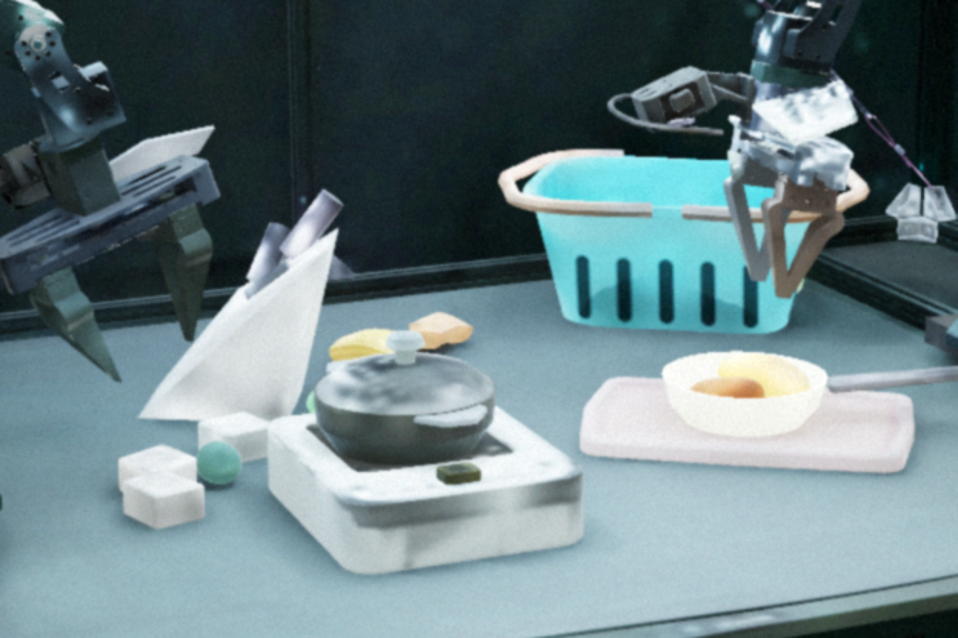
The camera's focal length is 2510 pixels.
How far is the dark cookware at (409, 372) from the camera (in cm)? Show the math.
True span ≈ 9.6 cm
Edge pixels: (330, 372), (480, 372)
Span in the image = 480 − 330 = 150 px
Depth = focal length × true span / span in the image = 2510 × 9.6 / 150 = 160.6 cm
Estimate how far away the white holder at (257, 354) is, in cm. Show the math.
True span ≈ 7.9 cm
Edge pixels: (221, 309), (304, 378)
Span in the image = √((304 − 221)² + (378 − 309)²) = 108 px
Depth = focal length × true span / span in the image = 2510 × 7.9 / 108 = 183.6 cm
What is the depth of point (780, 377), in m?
1.748
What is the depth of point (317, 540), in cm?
155.7
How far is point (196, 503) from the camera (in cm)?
159.7
